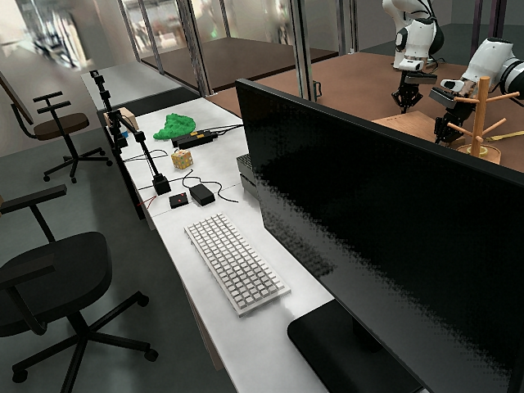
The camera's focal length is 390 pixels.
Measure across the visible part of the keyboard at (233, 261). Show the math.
Actual span ≈ 13.1 cm
Edges: (213, 274), (255, 248)
Apparent span = √((255 − 213)² + (274 − 248)²) = 49 px
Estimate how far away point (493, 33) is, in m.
2.146
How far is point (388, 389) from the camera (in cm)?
63.1
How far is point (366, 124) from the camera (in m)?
0.419
